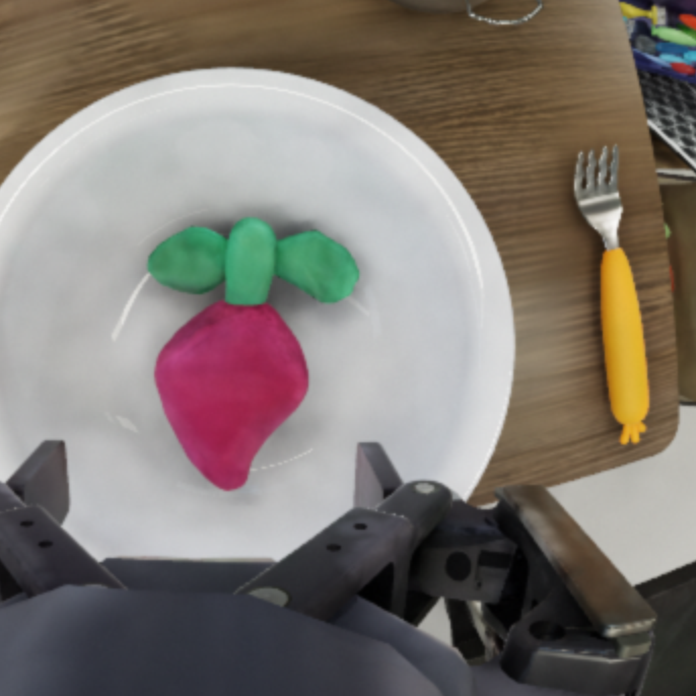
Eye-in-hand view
I need to know: is the beetroot plushie at pixel (216, 386) nearer the camera than the orange handled fork at pixel (632, 374) is? (Y/N) -> Y
The point at (252, 402) further away than the point at (516, 268)? (Y/N) -> N
Distance of the point at (619, 55) from the lens? No need to be exact. -> 30 cm
distance from camera to the point at (295, 232)? No need to be exact. -> 29 cm
depth from camera for the point at (406, 102)
No need to be exact. -> 29 cm
The point at (96, 575) closer than 20 cm to the lens? (Y/N) -> Y
how far the point at (295, 232) from the orange handled fork at pixel (632, 374)
No need to be exact. -> 18 cm
What distance separates the point at (510, 333) from the camera? No need to be exact. -> 24 cm
